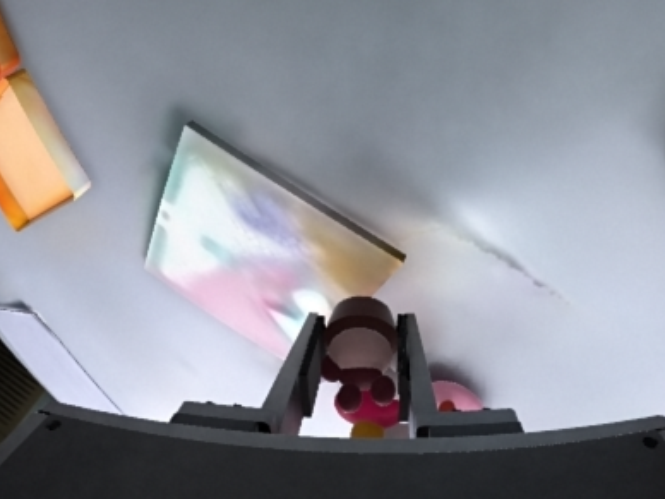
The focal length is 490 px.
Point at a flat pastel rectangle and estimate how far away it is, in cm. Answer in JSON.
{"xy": [244, 225], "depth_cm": 24.6}
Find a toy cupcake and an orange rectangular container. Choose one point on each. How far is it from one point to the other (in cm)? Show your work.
Toy cupcake: pixel (367, 324), depth ≈ 18.5 cm
Orange rectangular container: pixel (2, 115), depth ≈ 27.0 cm
Offset across the image ≈ 29.3 cm
Depth offset = 27.0 − 18.5 = 8.5 cm
Distance = √(offset across the image² + depth offset²) = √(29.3² + 8.5²) = 30.5 cm
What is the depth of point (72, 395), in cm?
56.0
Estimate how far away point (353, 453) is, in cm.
9.6
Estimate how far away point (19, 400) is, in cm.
139.5
